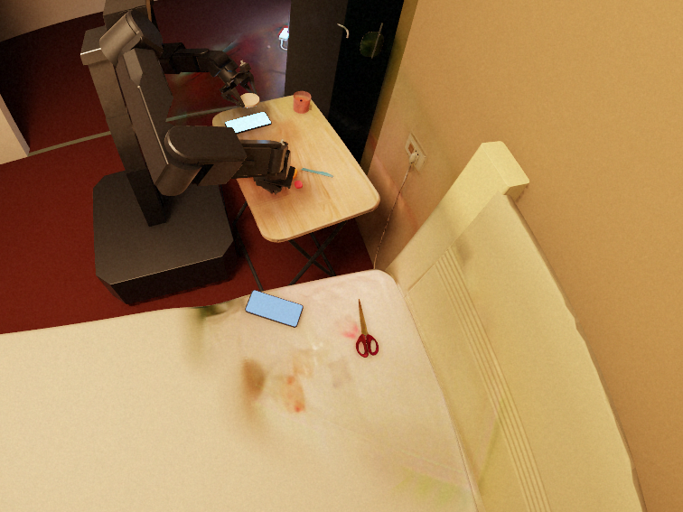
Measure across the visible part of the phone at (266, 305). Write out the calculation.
True size ≈ 15.7 cm
Endpoints: (248, 300), (299, 316)
Size in pixels = √((299 − 248)² + (316 − 300)²) = 53 px
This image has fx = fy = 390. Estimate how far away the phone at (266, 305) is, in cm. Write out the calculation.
Distance = focal length × true size ÷ size in pixels = 390 × 15.7 ÷ 53 = 115.5 cm
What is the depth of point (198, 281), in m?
1.630
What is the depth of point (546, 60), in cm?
62.7
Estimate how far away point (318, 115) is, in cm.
140.6
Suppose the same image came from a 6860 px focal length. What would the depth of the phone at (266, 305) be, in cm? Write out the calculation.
Distance = focal length × true size ÷ size in pixels = 6860 × 15.7 ÷ 53 = 2032.1 cm
